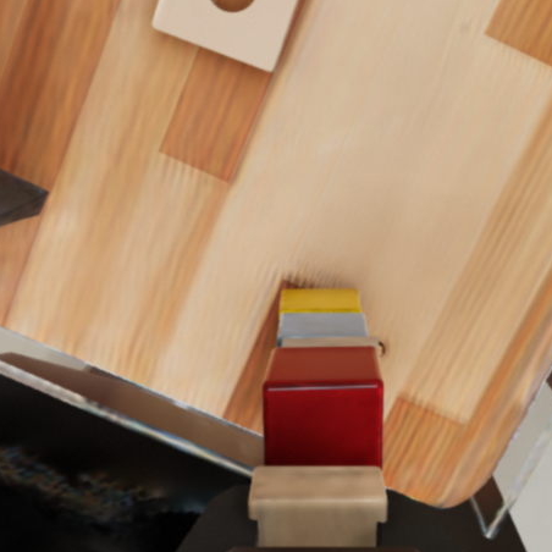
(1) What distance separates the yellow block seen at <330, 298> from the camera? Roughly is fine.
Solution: Somewhere near 27 centimeters.
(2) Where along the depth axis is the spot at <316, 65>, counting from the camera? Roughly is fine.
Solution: The camera is 27 centimeters from the spot at <316, 65>.
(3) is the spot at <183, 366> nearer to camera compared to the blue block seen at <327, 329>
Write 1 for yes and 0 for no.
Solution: 0
